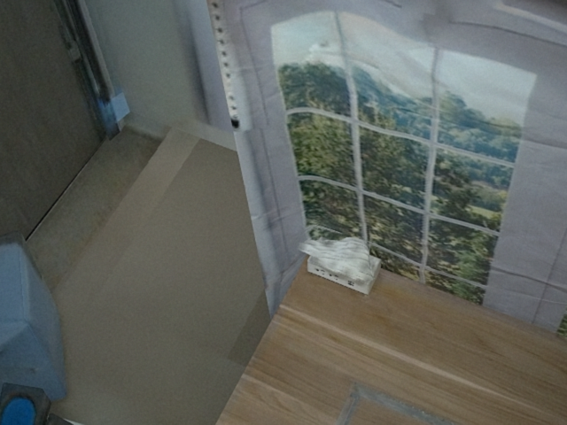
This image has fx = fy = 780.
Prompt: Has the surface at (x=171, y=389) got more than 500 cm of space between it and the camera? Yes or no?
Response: No.

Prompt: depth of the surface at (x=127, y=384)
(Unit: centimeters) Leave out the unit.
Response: 248

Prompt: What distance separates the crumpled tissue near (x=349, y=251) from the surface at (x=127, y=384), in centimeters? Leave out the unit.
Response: 117

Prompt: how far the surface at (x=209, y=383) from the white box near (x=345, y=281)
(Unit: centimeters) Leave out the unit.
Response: 99

